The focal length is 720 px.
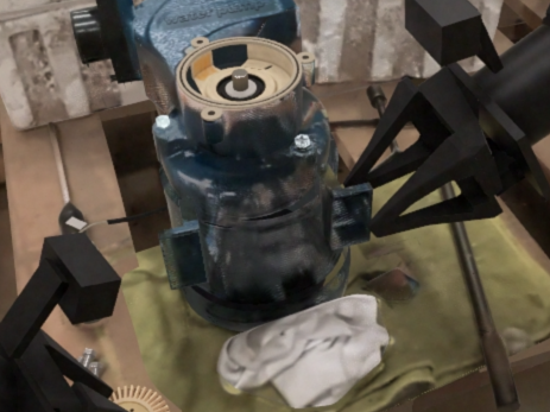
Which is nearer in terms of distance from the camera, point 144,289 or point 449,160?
point 449,160

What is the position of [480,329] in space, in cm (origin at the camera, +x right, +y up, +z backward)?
(14.6, -8.8, -51.3)

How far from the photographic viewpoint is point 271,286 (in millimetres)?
479

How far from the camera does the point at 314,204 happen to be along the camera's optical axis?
18.32 inches

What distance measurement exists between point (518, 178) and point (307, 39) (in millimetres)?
299

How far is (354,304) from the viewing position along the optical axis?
0.507m

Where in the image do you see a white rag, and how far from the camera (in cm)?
[333, 363], 47.4 cm

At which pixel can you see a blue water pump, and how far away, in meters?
(223,254), 0.467 meters

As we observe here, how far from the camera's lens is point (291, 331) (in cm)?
48.9

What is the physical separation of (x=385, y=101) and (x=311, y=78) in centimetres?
25.9

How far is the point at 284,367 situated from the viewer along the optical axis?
47.1 cm

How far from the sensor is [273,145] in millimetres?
442

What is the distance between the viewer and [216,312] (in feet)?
1.653

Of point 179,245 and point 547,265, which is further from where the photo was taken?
point 547,265

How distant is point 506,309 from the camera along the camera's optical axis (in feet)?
1.735

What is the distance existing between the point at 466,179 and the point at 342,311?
0.437 ft

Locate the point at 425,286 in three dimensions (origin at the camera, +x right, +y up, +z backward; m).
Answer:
(0.114, -0.061, -0.548)

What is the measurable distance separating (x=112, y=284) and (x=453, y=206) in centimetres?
21.3
